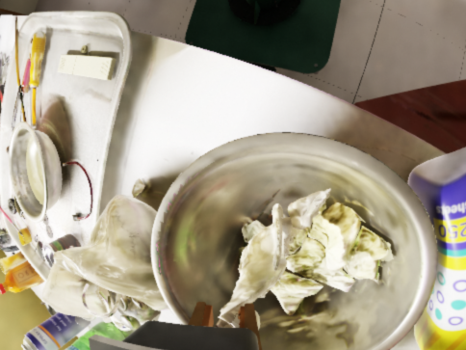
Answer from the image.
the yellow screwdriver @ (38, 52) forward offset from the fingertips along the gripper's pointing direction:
17.5cm
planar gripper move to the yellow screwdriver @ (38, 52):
30.2cm to the left; 21.6cm up
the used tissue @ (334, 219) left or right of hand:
right
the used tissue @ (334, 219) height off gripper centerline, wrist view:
2.3cm up
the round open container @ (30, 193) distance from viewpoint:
28.0cm
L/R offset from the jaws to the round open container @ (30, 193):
33.1cm to the left
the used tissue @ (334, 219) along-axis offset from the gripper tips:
6.8cm
